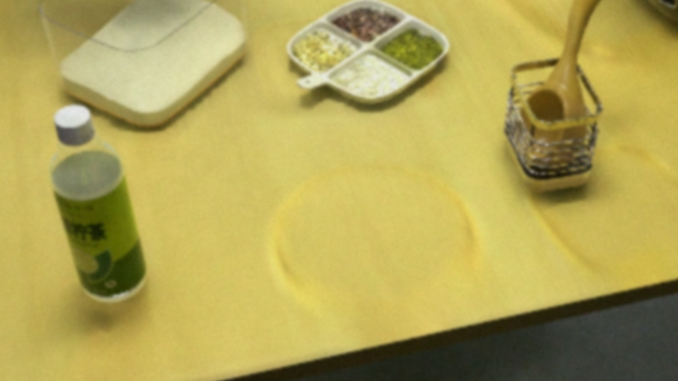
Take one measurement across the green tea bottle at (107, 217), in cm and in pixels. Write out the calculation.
Physical size ≈ 6.4 cm
Edge pixels: (63, 228), (133, 211)
Size in pixels = √((133 - 63)² + (228 - 211)²) = 72 px
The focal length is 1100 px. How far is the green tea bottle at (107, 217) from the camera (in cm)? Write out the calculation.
Depth = focal length × physical size / size in pixels = 1100 × 6.4 / 72 = 97.8 cm
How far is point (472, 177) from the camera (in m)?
1.20
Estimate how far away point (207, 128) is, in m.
1.25
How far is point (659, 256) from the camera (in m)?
1.13
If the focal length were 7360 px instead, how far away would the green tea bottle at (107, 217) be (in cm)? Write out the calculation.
Depth = focal length × physical size / size in pixels = 7360 × 6.4 / 72 = 654.2 cm
